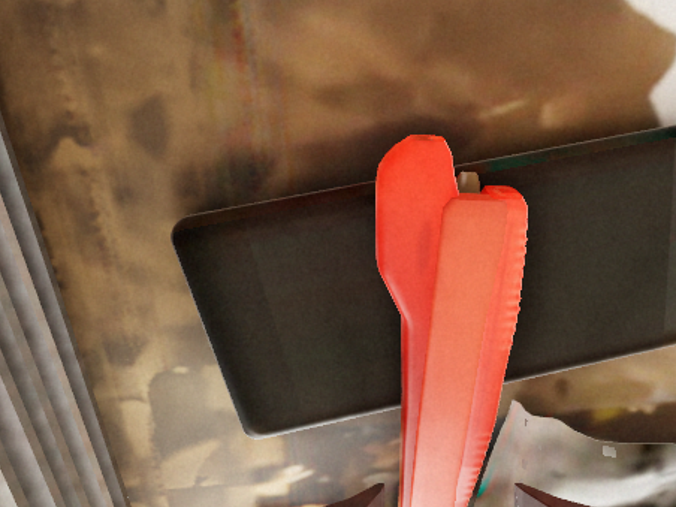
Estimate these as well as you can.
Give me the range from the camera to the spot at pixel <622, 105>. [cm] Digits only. 14.8
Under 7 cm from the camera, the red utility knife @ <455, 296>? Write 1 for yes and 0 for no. 0
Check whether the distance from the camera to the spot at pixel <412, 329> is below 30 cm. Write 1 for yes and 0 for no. 1
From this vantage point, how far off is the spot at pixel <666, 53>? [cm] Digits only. 14.2
